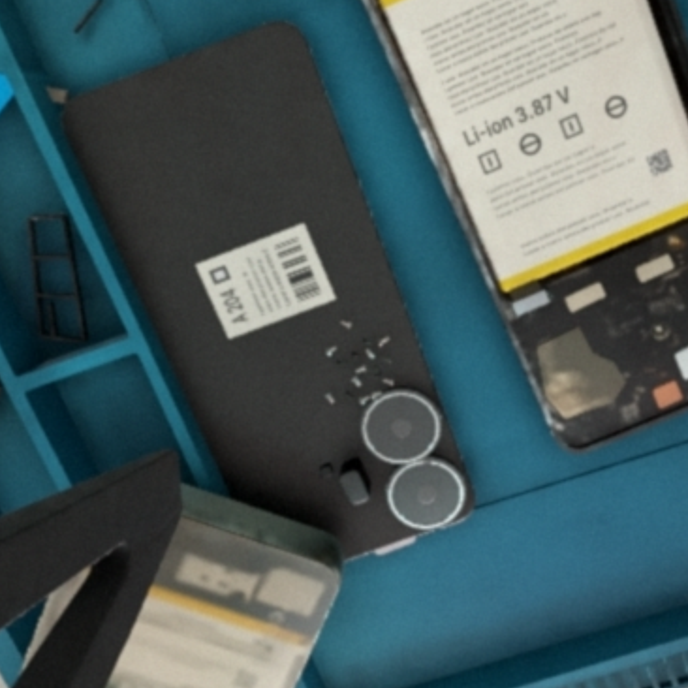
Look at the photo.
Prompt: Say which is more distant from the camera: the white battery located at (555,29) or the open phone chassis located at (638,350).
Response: The open phone chassis

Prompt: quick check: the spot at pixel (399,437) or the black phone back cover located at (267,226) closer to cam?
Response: The black phone back cover located at (267,226)

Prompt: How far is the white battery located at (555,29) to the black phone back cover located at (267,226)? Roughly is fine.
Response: 10 centimetres

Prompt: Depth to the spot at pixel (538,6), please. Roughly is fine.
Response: 8 centimetres

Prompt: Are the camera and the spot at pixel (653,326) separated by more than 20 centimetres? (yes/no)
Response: No

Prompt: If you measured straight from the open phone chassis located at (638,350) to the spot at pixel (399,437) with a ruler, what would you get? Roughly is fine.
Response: 8 centimetres

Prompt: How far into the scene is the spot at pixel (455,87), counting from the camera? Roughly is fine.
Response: 9 centimetres

